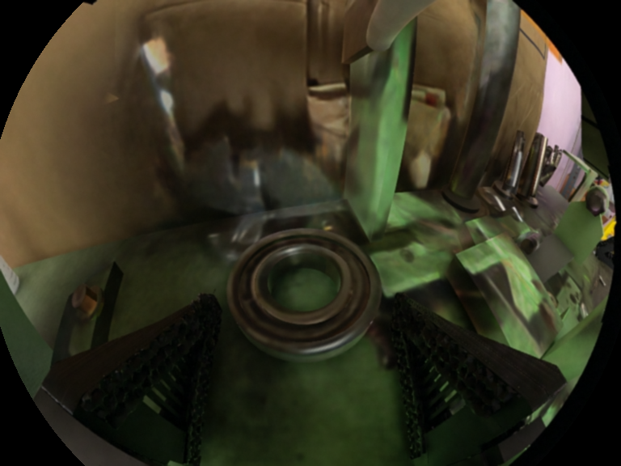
what correction lines the end effector up with the green machine at 369,193? horizontal and vertical
[a] left 4.3 cm / up 3.3 cm
[b] left 4.3 cm / down 3.3 cm
[c] right 4.3 cm / up 3.3 cm
[d] right 4.3 cm / down 3.3 cm
c
Are the gripper fingertips closer than 10 cm to the dark grey pipe?
[a] Yes
[b] No
b
State the lateral offset of pixel 284,103 with respect to the gripper tips. In centimeters, please.
left 1.5 cm
In which lateral direction, left or right, does the steel ball bearing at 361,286 sit relative to the gripper?
[a] left
[b] right
b
How would you describe where pixel 323,192 is, relative to the fingers, on all three gripper axes in centimeters?
right 1.5 cm / up 1.9 cm / forward 12.0 cm
